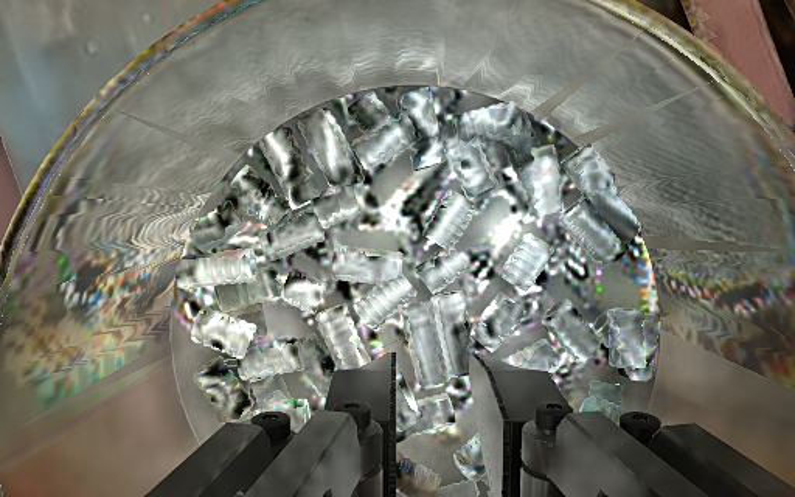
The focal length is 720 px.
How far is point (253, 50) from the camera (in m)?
0.139
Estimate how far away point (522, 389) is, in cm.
14.0
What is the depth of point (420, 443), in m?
0.209
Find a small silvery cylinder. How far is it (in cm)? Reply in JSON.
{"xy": [426, 330], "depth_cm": 19.7}
